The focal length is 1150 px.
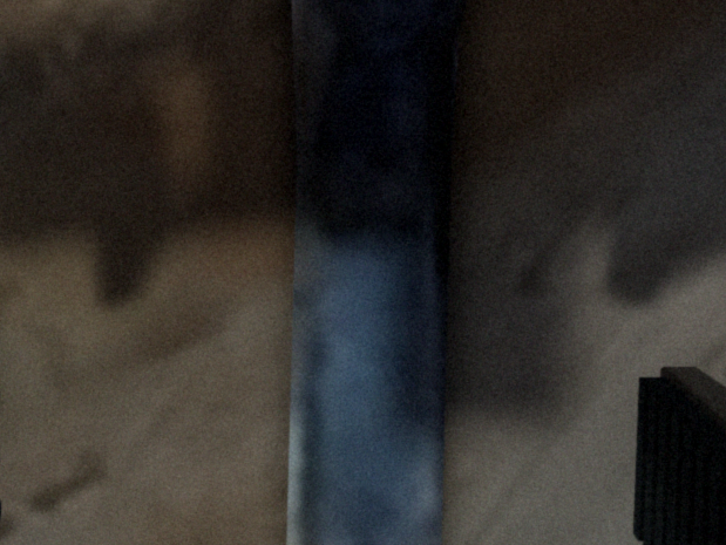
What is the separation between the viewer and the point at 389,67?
0.174 meters

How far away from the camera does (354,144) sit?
0.180 metres

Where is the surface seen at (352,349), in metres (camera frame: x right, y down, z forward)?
(-0.002, 0.013, 0.191)

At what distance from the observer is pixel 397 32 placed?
0.172 m

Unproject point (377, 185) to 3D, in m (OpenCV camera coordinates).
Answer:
(0.002, -0.014, 0.183)

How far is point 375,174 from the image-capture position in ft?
0.598

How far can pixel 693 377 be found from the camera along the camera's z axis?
0.433ft

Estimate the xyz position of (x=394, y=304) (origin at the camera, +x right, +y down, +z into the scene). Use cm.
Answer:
(0.5, 0.5, 18.9)

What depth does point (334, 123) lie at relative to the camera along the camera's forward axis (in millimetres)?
179

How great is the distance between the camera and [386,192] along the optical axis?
7.22 inches

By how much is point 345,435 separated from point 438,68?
0.064 m

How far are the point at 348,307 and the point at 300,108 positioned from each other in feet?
0.111

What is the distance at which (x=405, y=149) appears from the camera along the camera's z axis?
0.594ft

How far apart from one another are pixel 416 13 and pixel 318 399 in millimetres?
66

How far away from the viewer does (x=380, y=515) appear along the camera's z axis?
7.89 inches
